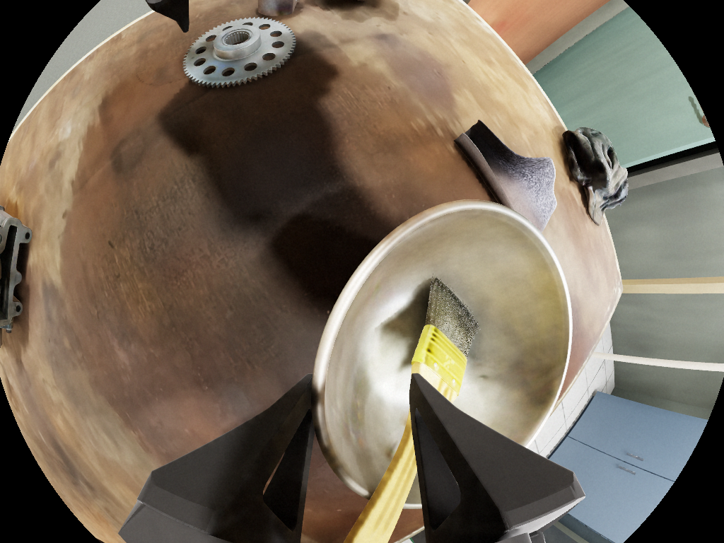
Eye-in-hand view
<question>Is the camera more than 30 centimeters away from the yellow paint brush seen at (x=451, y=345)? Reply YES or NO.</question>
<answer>NO.</answer>
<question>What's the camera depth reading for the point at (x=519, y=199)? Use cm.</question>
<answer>Estimated at 21.2 centimeters.</answer>
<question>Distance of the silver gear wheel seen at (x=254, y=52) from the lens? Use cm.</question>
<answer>I'd estimate 15.6 centimeters.</answer>
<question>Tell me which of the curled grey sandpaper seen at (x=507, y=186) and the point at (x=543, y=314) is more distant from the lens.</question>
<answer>The curled grey sandpaper seen at (x=507, y=186), it's more distant.</answer>
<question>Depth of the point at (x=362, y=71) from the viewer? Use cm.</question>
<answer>Roughly 18.3 centimeters from the viewpoint.</answer>
